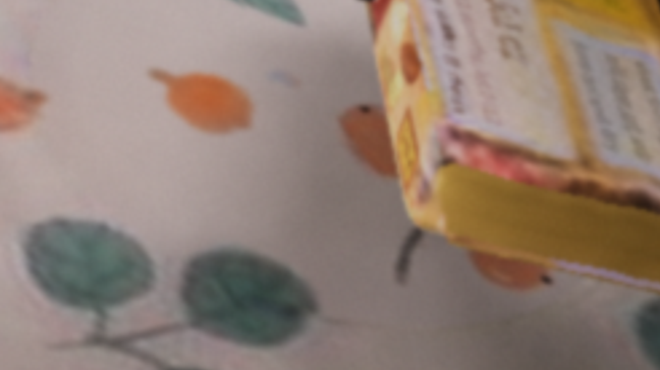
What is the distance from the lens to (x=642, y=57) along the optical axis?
0.619 meters

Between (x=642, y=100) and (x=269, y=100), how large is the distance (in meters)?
0.140

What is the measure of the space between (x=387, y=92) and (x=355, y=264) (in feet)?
0.281

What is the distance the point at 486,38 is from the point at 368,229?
0.101m

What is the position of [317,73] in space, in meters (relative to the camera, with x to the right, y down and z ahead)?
(-0.003, -0.031, 0.731)

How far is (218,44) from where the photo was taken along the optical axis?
725 millimetres

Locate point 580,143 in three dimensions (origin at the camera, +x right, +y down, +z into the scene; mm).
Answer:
(55, -9, 585)

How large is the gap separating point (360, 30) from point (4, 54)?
11.3 cm

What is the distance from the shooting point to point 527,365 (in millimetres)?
672

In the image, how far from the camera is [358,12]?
0.759 m

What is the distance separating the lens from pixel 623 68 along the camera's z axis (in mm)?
614

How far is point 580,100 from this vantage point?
59.7cm

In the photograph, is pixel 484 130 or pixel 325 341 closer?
pixel 484 130

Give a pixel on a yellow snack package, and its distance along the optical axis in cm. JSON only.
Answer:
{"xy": [505, 164], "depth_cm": 57.2}

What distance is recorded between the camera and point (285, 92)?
72.0 centimetres

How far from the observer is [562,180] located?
1.887ft
